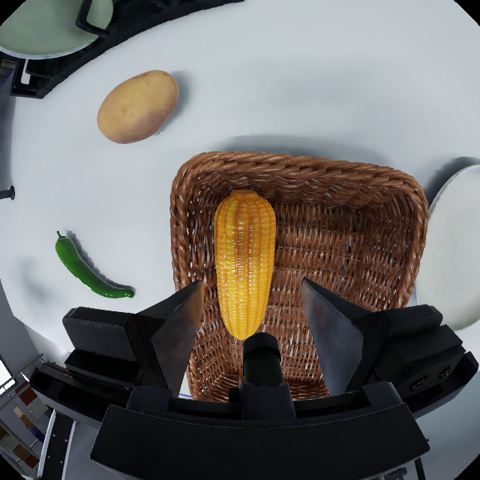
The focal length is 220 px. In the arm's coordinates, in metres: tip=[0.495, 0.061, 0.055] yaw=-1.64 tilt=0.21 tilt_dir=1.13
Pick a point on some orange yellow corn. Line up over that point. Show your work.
Orange yellow corn: pixel (254, 220)
Spot straight below the gripper: (261, 268)
Error right in the image ≈ -0.003 m
Error up in the image ≈ 0.036 m
Image right, in the arm's axes = (cos(yaw), sin(yaw)) = (cos(-1.64), sin(-1.64)) = (-0.069, -0.998)
Image up, in the arm's axes = (-sin(yaw), cos(yaw)) = (0.998, -0.069)
Move = error right × image right + error up × image up = -0.003 × (-0.069, -0.998) + 0.036 × (0.998, -0.069) = (0.036, 0.001) m
Target = tip + move = (0.495, 0.061) + (0.036, 0.001) = (0.531, 0.062) m
Distance to move = √(0.036² + 0.001²) = 0.036 m
Lined up already (within 0.02 m)? 0.036 ≥ 0.02, so no
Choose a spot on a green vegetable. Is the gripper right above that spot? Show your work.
Green vegetable: pixel (82, 272)
Spot straight below the gripper: (261, 268)
Error right in the image ≈ -0.254 m
Error up in the image ≈ -0.048 m
Image right, in the arm's axes = (cos(yaw), sin(yaw)) = (cos(-1.64), sin(-1.64)) = (-0.069, -0.998)
Image up, in the arm's axes = (-sin(yaw), cos(yaw)) = (0.998, -0.069)
Move = error right × image right + error up × image up = -0.254 × (-0.069, -0.998) + (-0.048) × (0.998, -0.069) = (-0.030, 0.257) m
Target = tip + move = (0.495, 0.061) + (-0.030, 0.257) = (0.465, 0.318) m
Distance to move = √((-0.030)² + 0.257²) = 0.259 m
Lined up (within 0.02 m)? 0.259 ≥ 0.02, so no
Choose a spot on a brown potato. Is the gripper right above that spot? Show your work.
Brown potato: pixel (136, 100)
Spot straight below the gripper: (261, 268)
Error right in the image ≈ -0.103 m
Error up in the image ≈ 0.139 m
Image right, in the arm's axes = (cos(yaw), sin(yaw)) = (cos(-1.64), sin(-1.64)) = (-0.069, -0.998)
Image up, in the arm's axes = (-sin(yaw), cos(yaw)) = (0.998, -0.069)
Move = error right × image right + error up × image up = -0.103 × (-0.069, -0.998) + 0.139 × (0.998, -0.069) = (0.146, 0.093) m
Target = tip + move = (0.495, 0.061) + (0.146, 0.093) = (0.641, 0.154) m
Distance to move = √(0.146² + 0.093²) = 0.173 m
Lined up (within 0.02 m)? 0.173 ≥ 0.02, so no
